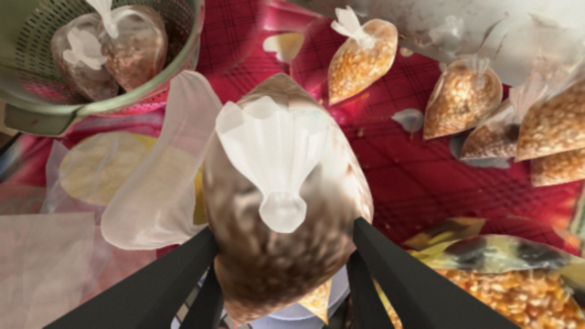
1. Need depth of the point at (x=425, y=1) from the camera. (Unit: inches)
17.5
2. What is the distance between the camera and the point at (x=124, y=68)? (Unit: inches)
11.0
3. I need the actual distance from the point at (x=309, y=4) to the point at (x=319, y=111), not the on-screen one. (Unit: inches)
26.0
4. Let me know the depth of the point at (x=309, y=4). (Unit: inches)
24.6
5. Estimate the true distance between the point at (x=299, y=4) and the point at (x=363, y=131). (Unit: inches)
20.2
